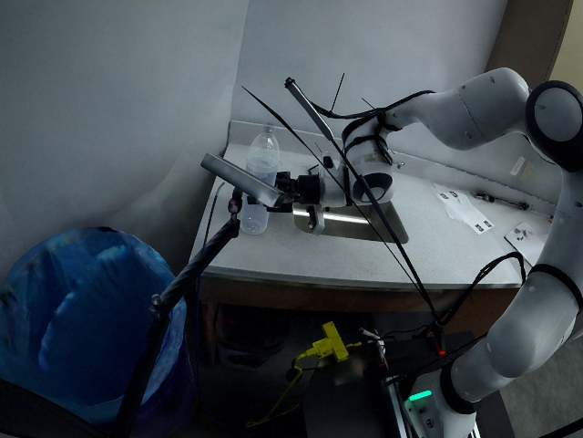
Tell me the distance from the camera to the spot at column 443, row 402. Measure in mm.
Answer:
422
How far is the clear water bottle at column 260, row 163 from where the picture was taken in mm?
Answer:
569
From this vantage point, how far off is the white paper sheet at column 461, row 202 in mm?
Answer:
1133
